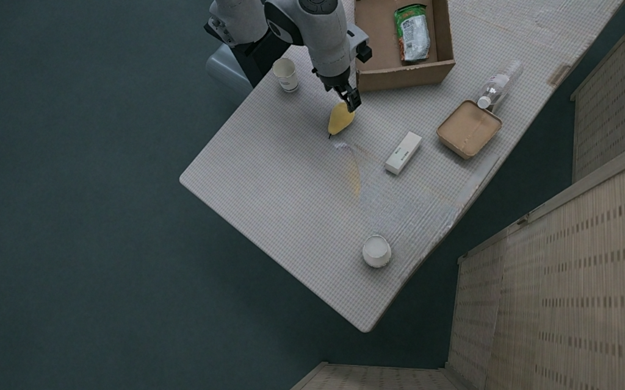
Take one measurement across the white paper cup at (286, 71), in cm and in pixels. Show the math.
True size ≈ 10.3 cm
Edge pixels: (278, 59), (297, 88)
Size in pixels = √((297 − 278)² + (88 − 59)²) = 35 px
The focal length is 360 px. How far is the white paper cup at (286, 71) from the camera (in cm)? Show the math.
Depth = focal length × true size / size in pixels = 360 × 10.3 / 35 = 105.9 cm
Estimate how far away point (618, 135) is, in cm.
122.7
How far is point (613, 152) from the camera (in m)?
1.24
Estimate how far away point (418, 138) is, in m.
0.94
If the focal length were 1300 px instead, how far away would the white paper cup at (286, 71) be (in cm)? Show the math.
Depth = focal length × true size / size in pixels = 1300 × 10.3 / 35 = 382.6 cm
